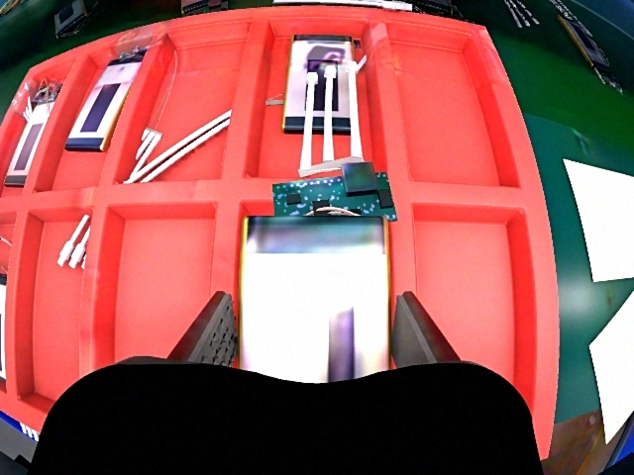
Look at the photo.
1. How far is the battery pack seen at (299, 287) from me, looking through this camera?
Approx. 4.3in
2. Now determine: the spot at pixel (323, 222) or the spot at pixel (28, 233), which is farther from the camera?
The spot at pixel (28, 233)
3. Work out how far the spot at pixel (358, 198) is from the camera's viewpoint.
Approx. 5.2in
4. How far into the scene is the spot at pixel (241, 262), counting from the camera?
Approx. 4.5in
